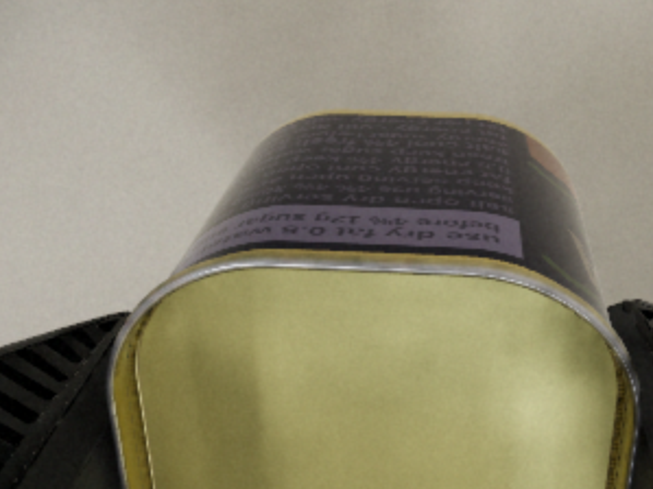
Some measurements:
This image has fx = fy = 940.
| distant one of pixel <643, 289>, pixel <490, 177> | pixel <643, 289> |
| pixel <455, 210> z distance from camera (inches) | 4.0 |
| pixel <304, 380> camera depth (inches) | 4.0 |
